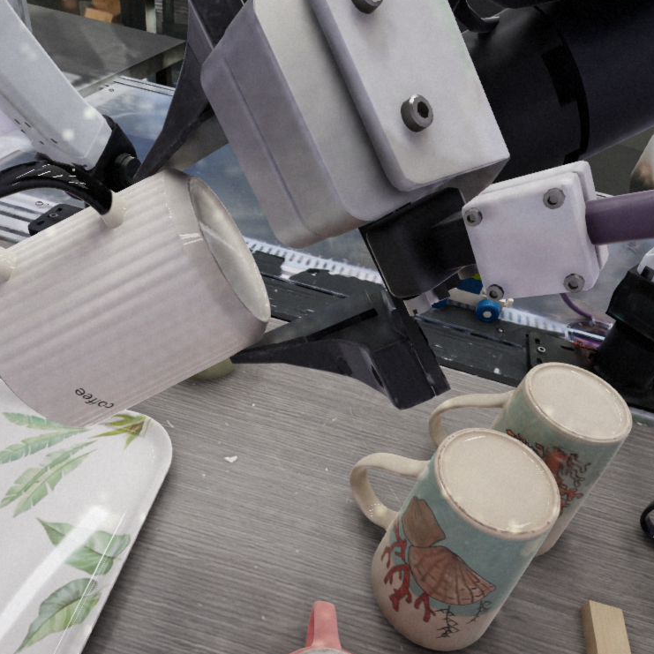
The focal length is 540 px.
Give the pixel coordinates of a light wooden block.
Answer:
[611, 646]

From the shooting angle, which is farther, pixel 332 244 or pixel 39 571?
pixel 332 244

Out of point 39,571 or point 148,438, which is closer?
point 39,571

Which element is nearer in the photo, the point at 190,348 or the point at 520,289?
the point at 520,289

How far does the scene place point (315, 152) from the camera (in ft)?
0.289

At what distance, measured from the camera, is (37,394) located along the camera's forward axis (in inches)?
8.46

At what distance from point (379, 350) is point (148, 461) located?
33.7 cm

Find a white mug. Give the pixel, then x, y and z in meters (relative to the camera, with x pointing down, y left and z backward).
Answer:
(176, 315), at (-0.004, 0.058, -0.206)

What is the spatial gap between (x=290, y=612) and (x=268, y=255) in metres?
0.430

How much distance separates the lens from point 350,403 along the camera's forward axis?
1.724 ft

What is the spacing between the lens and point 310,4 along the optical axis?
0.090m

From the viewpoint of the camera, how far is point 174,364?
0.731 ft

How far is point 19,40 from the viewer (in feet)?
1.355

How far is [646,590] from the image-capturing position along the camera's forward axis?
1.393ft

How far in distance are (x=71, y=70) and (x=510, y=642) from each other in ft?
4.002

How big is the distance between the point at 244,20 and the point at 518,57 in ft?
0.351

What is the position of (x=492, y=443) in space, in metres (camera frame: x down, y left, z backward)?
(0.073, -0.104, -0.336)

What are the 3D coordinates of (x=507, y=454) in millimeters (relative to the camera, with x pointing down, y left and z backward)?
(79, -112, -331)

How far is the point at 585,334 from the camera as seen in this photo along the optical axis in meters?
0.670
